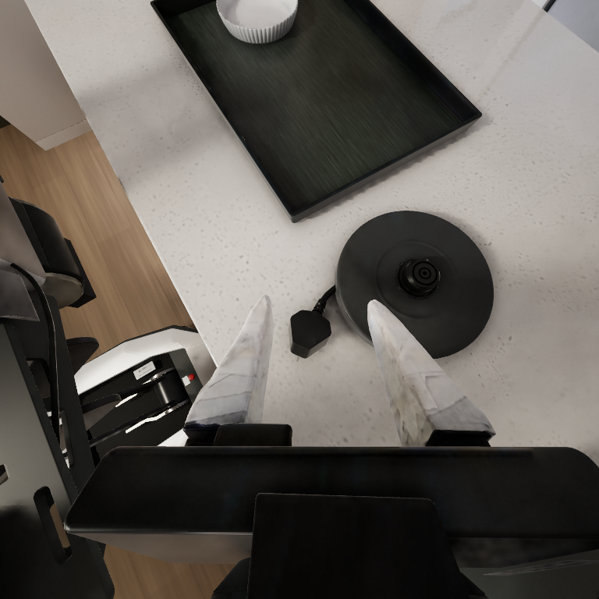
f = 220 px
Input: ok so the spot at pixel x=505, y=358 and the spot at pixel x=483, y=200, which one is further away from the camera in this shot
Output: the spot at pixel x=483, y=200
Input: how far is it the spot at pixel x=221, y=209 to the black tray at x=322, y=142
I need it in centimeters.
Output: 13.6 centimeters
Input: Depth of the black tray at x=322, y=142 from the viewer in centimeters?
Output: 24.5 centimeters
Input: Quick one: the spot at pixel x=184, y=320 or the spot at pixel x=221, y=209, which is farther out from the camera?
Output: the spot at pixel x=184, y=320
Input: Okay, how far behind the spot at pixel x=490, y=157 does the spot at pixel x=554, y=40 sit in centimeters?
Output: 4.1 centimeters
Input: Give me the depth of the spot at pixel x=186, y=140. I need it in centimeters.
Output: 25.1 centimeters
